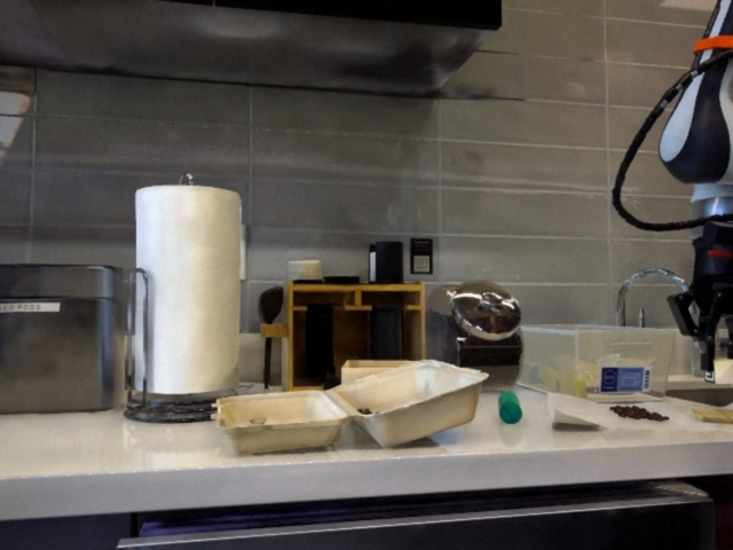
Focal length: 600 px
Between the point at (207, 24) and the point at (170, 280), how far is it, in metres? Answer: 0.435 m
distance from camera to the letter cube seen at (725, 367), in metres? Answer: 0.803 m
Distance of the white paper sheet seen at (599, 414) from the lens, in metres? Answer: 0.863 m
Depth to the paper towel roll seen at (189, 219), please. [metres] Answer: 0.813 m
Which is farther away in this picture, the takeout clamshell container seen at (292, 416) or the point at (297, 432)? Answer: the takeout clamshell container seen at (292, 416)
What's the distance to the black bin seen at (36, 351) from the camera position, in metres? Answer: 0.856 m
